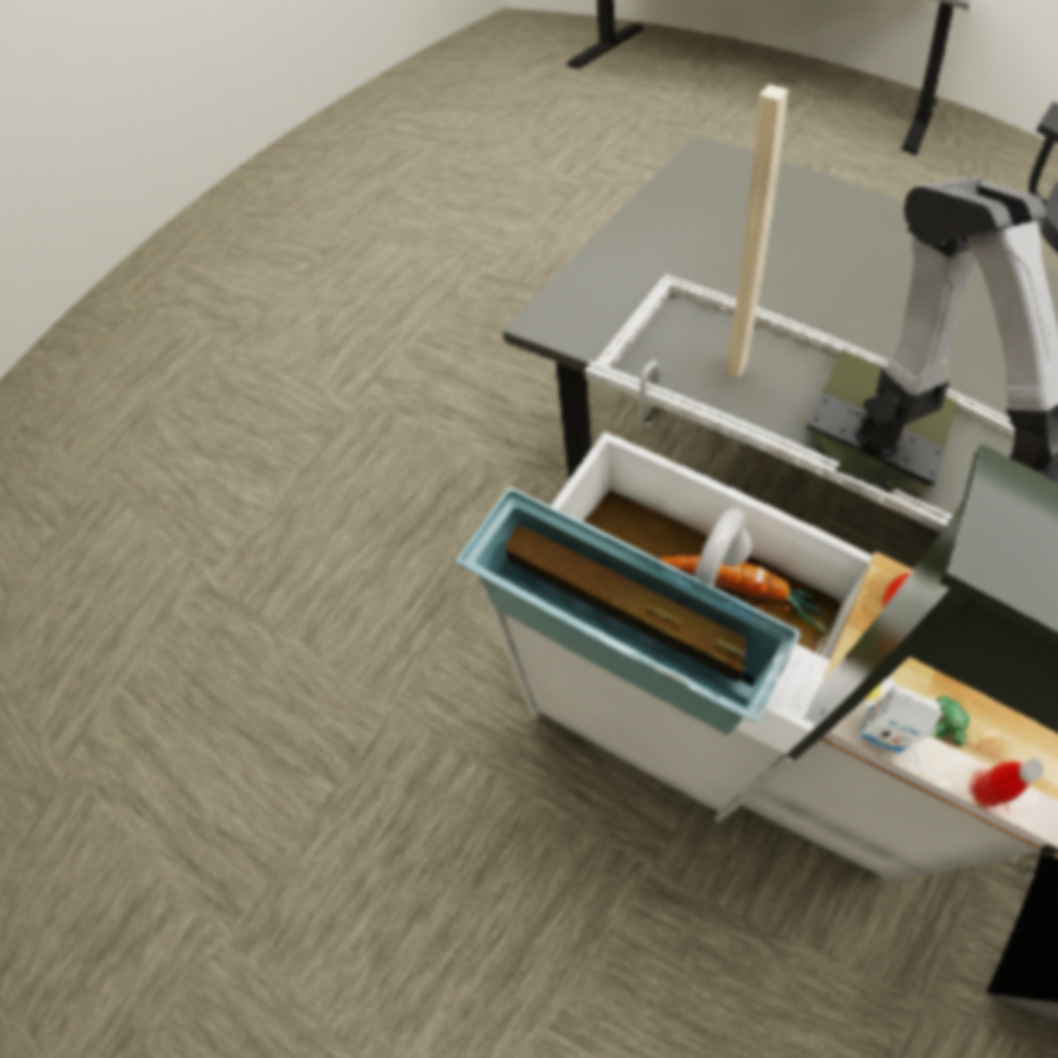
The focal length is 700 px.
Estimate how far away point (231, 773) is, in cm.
130.8
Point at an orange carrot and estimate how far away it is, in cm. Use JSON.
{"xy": [725, 574], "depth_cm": 90.6}
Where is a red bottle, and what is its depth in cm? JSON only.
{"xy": [996, 783], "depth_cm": 49.4}
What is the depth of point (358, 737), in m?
1.328
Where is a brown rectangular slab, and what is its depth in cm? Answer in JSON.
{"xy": [567, 567], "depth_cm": 66.5}
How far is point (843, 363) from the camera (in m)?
0.962
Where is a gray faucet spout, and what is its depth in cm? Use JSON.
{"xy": [720, 543], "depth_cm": 60.3}
